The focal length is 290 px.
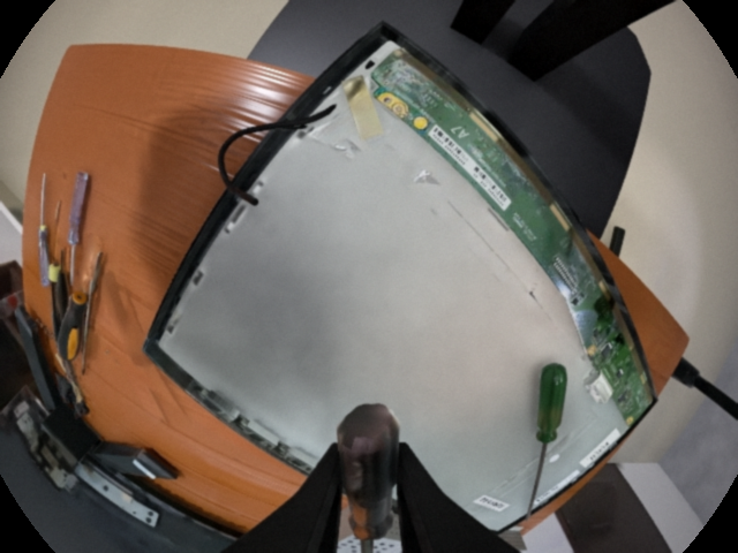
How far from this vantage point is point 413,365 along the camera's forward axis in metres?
0.144

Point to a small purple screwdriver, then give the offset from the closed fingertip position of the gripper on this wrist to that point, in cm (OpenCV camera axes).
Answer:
[43,263], offset (-29.4, -7.6, 4.8)

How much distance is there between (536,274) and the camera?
132mm

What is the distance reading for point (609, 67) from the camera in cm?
28.2

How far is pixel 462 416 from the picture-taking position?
155mm

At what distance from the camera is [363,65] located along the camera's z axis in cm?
10.6

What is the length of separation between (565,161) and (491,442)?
0.390m

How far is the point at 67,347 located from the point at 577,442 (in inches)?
17.35

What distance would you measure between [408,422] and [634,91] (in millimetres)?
649

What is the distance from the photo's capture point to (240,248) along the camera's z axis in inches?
5.02

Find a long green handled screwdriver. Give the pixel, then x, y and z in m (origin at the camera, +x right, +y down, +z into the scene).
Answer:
(549, 393), at (0.105, 0.068, 0.135)

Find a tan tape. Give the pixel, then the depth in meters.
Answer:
[373,126], 0.113 meters

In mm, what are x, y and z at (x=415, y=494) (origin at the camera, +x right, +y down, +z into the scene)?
(11, 53, 55)

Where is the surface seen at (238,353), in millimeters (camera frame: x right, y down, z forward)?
(-71, 42, 142)

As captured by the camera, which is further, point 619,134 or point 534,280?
point 619,134

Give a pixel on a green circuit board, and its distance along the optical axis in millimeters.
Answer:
(445, 115), 111 millimeters

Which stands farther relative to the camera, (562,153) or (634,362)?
(562,153)

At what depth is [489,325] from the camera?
0.456 feet

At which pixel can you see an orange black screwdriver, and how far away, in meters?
(70, 332), 0.140 meters

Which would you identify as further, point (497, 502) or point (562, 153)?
point (562, 153)

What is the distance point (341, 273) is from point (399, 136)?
67 millimetres

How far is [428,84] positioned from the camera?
0.353 ft

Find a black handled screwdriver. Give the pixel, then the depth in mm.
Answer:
[366, 463], 73 mm
